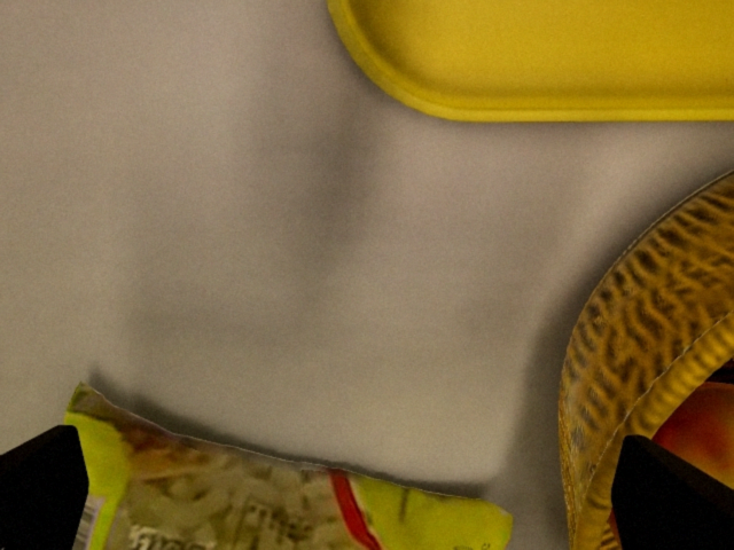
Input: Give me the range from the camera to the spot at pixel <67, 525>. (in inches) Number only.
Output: 4.2
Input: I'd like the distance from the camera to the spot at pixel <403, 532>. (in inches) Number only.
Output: 10.1
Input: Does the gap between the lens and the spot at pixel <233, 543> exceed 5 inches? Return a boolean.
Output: True
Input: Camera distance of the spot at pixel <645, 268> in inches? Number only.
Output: 8.4
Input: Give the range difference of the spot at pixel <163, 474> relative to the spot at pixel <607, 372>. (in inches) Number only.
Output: 1.7
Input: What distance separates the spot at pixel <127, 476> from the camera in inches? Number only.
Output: 9.4
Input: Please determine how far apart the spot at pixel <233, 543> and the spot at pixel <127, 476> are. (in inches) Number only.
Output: 1.7
